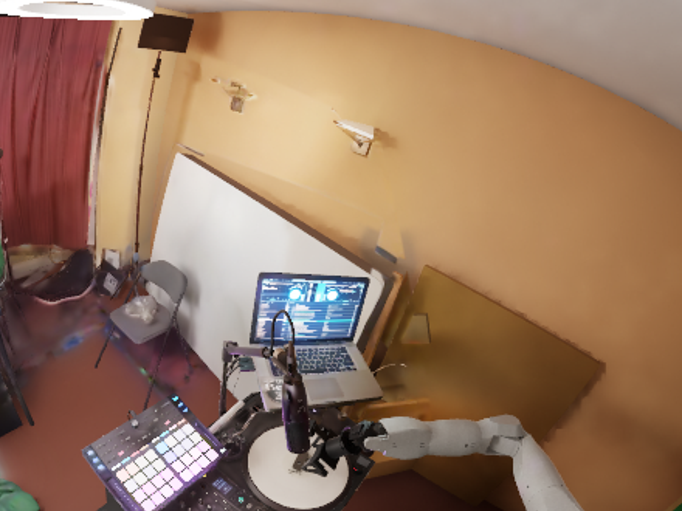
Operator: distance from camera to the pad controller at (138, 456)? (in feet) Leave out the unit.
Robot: 2.4
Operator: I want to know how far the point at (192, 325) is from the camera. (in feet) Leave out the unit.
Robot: 8.1
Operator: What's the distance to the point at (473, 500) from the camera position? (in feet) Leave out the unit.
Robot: 6.0
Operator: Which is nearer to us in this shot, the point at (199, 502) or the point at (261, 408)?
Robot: point at (199, 502)
